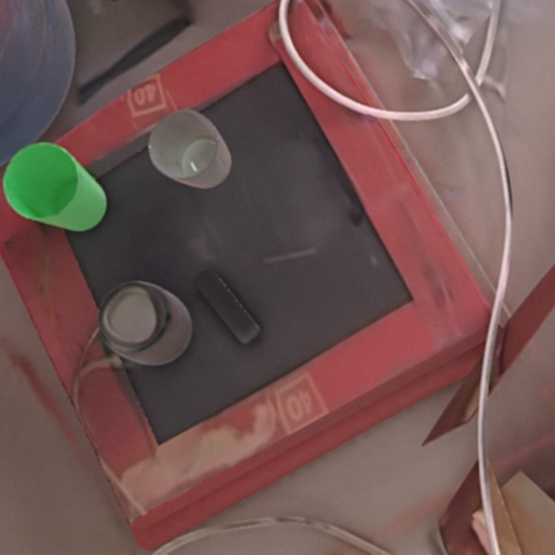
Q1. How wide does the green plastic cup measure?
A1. Probably around 0.07 m.

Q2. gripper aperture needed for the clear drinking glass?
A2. Probably around 0.07 m.

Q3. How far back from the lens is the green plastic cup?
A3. That's 2.36 m.

